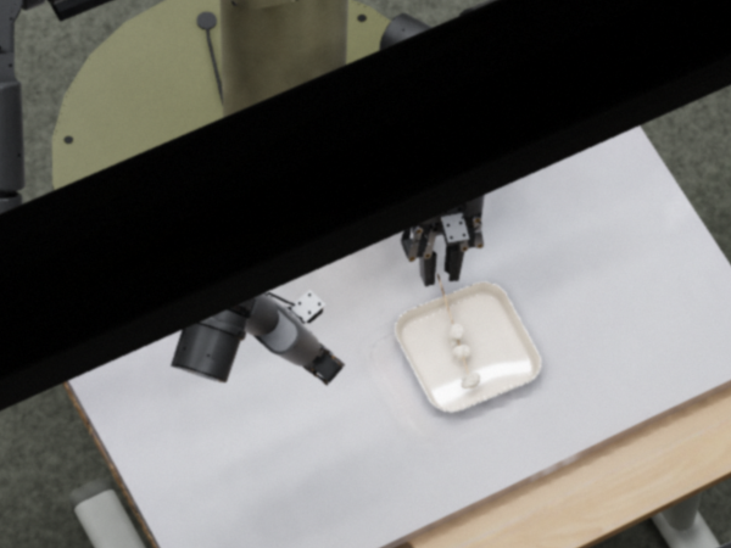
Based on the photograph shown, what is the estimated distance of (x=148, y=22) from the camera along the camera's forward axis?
4.663 m

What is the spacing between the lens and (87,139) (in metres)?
4.572

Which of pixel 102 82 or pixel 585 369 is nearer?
pixel 585 369

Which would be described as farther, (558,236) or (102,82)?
(102,82)

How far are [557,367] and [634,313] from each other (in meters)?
0.124

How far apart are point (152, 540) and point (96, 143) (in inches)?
28.59

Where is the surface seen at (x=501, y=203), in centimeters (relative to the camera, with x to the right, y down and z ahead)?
(17.2, -8.9, 426.1)

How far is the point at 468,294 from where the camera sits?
418.9 centimetres

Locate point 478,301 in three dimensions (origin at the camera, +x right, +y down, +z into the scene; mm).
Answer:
(140, 34, 4190)

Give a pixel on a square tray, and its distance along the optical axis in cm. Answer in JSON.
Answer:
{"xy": [490, 328], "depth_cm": 417.2}

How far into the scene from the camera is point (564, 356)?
4.160 meters

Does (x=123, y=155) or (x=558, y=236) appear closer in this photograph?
(x=558, y=236)

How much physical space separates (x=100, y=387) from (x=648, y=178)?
749mm

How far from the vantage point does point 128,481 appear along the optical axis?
4.065m

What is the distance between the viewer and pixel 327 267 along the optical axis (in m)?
4.211

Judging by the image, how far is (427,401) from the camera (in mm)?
4126

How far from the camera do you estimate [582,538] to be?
4068 mm

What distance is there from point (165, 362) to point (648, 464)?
1.987 feet
